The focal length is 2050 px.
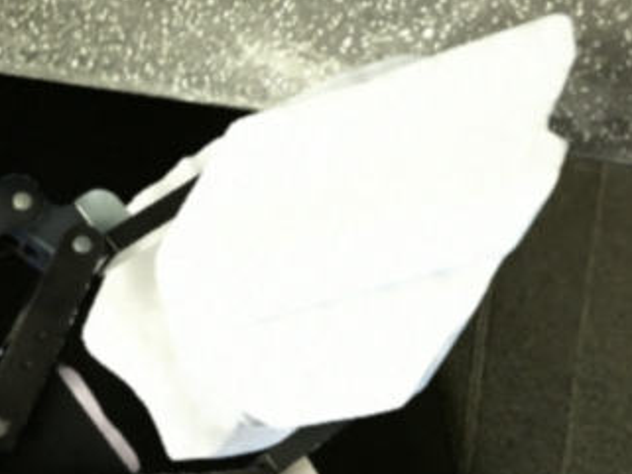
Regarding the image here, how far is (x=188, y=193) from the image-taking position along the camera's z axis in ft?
1.834

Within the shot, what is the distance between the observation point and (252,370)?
0.526 m

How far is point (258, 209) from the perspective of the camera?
53.2 centimetres

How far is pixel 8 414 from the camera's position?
518mm

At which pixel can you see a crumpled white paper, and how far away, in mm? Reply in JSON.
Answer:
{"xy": [438, 166], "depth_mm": 538}

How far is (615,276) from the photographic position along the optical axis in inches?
62.30

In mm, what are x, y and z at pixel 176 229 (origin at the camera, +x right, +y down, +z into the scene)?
(-37, -2, 538)

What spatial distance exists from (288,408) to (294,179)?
0.060 m

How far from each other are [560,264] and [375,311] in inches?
43.00

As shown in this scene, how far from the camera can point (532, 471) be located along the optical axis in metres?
1.627

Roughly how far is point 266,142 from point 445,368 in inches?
45.02

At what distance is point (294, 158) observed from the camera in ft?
1.768

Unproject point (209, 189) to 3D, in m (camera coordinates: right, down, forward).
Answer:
(-0.028, -0.012, 0.537)

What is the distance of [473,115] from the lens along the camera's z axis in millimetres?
547
